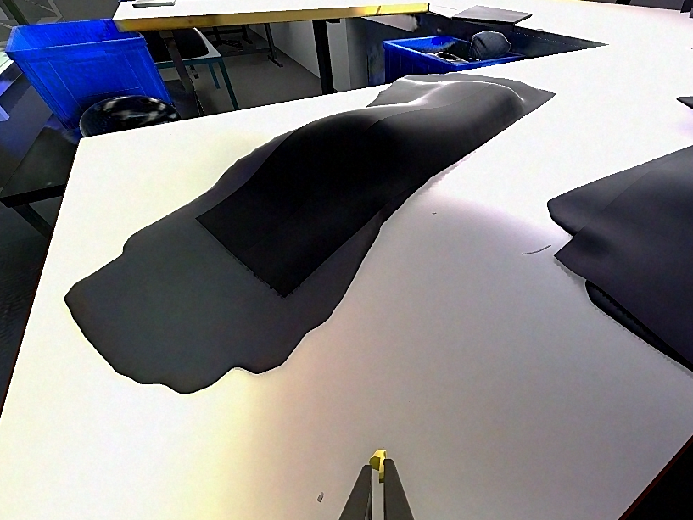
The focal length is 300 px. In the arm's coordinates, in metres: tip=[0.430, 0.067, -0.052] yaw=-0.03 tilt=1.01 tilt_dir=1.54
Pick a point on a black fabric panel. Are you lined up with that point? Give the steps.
Black fabric panel: pixel (284, 218)
Where the gripper would land, going straight down: (379, 483)
Error right in the picture ~ -0.082 m
Error up in the picture ~ 0.178 m
Picture right, in the arm's axes = (cos(yaw), sin(yaw)) = (cos(-0.03), sin(-0.03)) = (1.000, -0.030)
Picture up, in the arm's axes = (-sin(yaw), cos(yaw)) = (0.030, 1.000)
Move = error right * picture right + error up * picture up = -0.082 * (1.000, -0.030) + 0.178 * (0.030, 1.000) = (-0.077, 0.180) m
New position = tip + move = (0.430, 0.067) + (-0.077, 0.180) = (0.353, 0.247) m
Distance to move = sqrt((-0.077)**2 + 0.180**2) = 0.196 m
Lined up (within 0.02 m)? 0.196 >= 0.02, so no
